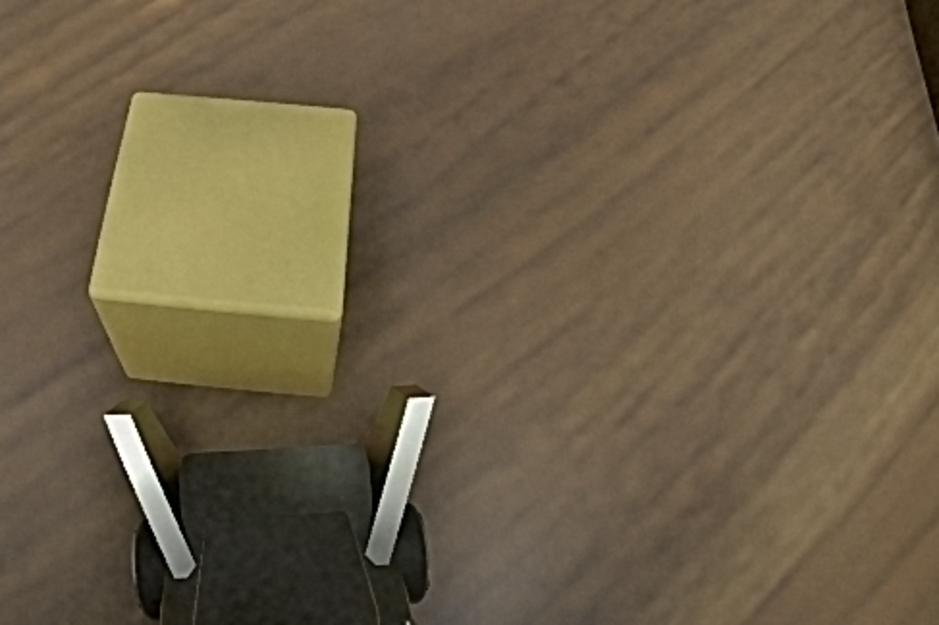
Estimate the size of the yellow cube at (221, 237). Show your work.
Actual size ≈ 3.4 cm
Edges: (208, 385), (234, 100)
Apparent size = √((234 − 208)² + (385 − 100)²) = 286 px
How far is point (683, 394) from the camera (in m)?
0.114
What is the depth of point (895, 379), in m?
0.117
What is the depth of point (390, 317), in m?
0.117
